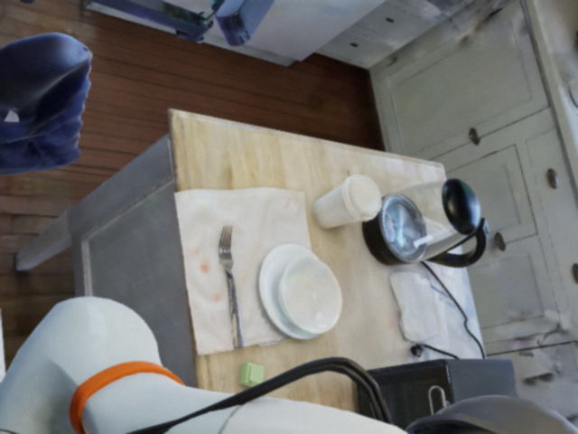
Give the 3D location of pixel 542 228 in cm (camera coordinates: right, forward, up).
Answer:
(92.8, 229.2, -4.1)

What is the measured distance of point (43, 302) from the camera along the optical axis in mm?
1741

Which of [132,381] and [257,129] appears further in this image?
[257,129]

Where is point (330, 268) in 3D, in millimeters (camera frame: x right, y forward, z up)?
(81, 1213, -99)

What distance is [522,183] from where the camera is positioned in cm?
236.2

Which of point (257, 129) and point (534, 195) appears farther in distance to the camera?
point (534, 195)

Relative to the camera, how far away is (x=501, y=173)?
244.0 centimetres

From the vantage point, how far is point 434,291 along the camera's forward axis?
4.626 ft

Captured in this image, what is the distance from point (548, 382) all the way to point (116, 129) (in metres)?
1.737

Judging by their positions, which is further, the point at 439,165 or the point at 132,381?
the point at 439,165

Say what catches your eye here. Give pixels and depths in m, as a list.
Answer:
- white bowl (308,284): 1.145 m
- white paper towel (413,305): 1.320 m
- fork (236,325): 1.019 m
- white paper cup (330,205): 1.179 m
- light green toy block (253,375): 0.991 m
- glass electric kettle (435,222): 1.185 m

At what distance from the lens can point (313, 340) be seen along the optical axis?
1.129 m

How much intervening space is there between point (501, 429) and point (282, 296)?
0.698 meters

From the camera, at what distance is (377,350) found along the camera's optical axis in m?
1.230

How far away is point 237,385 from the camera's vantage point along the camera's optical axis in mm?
995

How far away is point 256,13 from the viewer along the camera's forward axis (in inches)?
25.69

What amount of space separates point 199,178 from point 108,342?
0.620 metres

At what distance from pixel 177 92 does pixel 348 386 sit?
4.750 ft
